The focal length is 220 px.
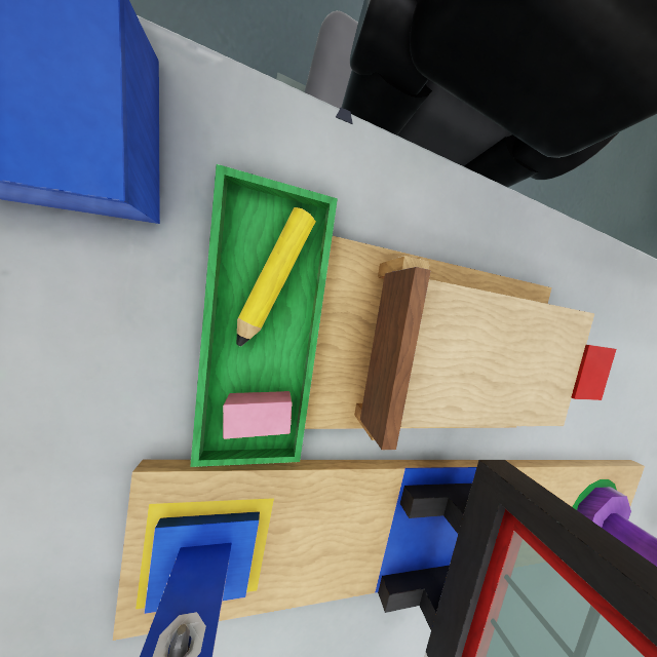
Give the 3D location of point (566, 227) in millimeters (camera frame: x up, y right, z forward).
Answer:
(86, 203, 184)

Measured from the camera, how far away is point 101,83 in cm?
7.9

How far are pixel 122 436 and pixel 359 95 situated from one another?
44.9 centimetres

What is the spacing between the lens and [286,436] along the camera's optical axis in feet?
0.461

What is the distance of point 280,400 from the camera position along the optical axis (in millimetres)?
123

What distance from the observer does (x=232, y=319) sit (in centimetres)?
12.3

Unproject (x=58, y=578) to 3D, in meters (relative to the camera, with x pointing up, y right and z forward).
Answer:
(-0.146, -0.158, 0.126)

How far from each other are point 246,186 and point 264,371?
0.336 feet

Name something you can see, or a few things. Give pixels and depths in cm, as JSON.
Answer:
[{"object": "blue rectangular box", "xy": [141, 110], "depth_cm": 9.4}, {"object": "eraser", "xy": [238, 408], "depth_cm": 11.6}, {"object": "pencil", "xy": [249, 317], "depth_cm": 11.3}]

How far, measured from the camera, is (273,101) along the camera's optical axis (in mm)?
119

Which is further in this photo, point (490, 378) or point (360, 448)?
point (360, 448)

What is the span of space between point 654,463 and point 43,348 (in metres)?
0.607

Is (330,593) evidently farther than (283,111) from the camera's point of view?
Yes

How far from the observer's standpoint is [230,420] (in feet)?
0.379

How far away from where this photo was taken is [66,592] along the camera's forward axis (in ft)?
0.421

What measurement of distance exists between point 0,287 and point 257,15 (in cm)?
109.7

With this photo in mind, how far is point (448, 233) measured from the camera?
15.7 centimetres
